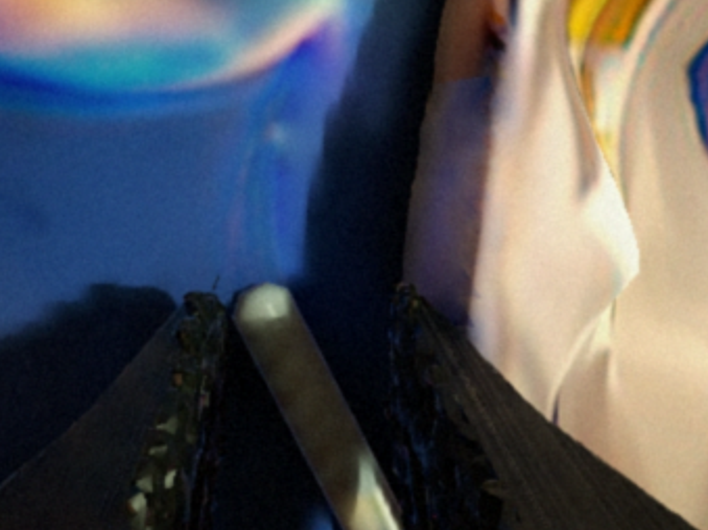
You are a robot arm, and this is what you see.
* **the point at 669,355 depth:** 11.5 cm
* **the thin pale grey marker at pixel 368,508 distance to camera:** 11.4 cm
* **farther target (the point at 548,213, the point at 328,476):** The point at 328,476
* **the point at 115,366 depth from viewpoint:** 10.9 cm
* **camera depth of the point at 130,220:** 10.7 cm
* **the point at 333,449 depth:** 11.2 cm
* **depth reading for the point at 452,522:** 6.9 cm
